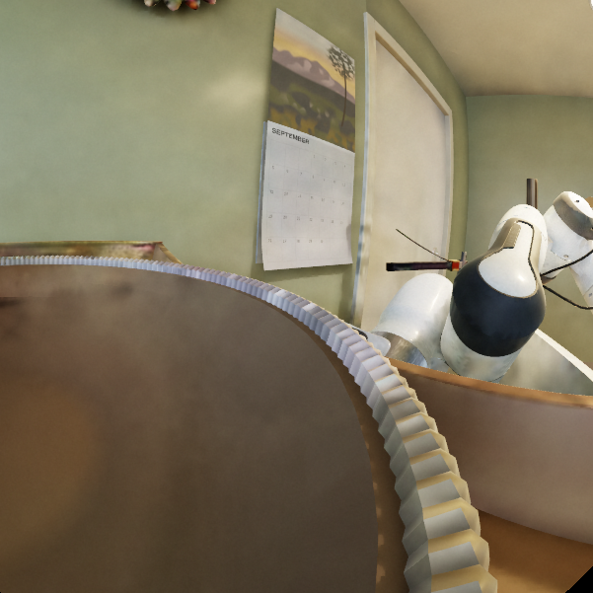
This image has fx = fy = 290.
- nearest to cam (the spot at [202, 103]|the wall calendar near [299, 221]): spot at [202, 103]
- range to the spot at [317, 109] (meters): 0.58
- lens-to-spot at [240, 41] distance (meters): 0.41
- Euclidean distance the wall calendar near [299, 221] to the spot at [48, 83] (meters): 0.55
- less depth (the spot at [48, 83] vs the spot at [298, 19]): spot at [48, 83]
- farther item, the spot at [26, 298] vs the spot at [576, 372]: spot at [576, 372]
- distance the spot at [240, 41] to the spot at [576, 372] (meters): 0.72
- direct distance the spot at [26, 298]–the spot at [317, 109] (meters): 0.67
